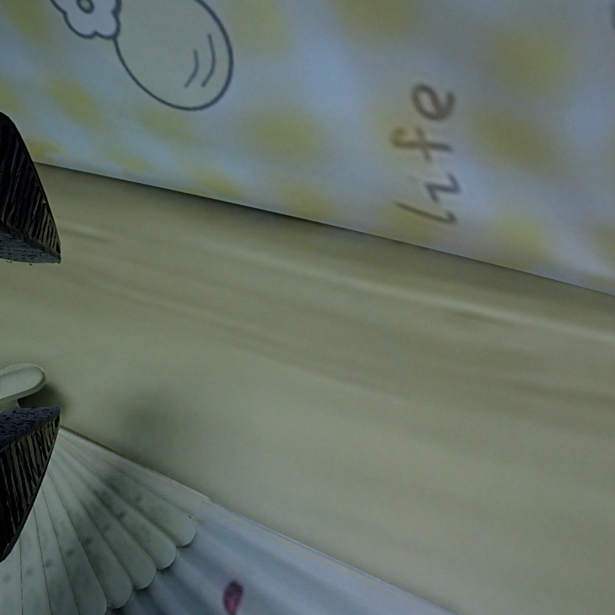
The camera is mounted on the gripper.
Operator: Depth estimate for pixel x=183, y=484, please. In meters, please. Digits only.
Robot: 0.229
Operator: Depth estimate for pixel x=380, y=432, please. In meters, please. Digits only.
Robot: 0.236
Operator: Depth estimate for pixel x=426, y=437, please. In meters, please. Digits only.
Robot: 0.234
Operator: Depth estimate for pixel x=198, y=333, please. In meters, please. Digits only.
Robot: 0.268
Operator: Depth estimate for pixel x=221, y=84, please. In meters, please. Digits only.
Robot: 0.246
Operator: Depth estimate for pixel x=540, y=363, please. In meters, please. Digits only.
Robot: 0.250
